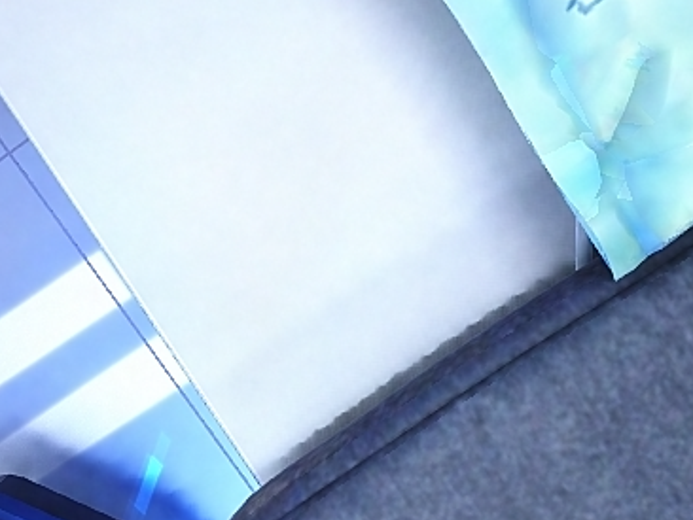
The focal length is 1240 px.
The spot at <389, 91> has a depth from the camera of 11.5 inches.
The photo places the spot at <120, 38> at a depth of 11.5 inches.
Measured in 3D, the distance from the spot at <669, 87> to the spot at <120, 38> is 5.0 inches.
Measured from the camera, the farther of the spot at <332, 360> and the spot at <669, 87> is the spot at <332, 360>.
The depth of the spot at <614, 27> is 9.6 inches.
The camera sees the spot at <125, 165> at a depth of 11.6 inches.
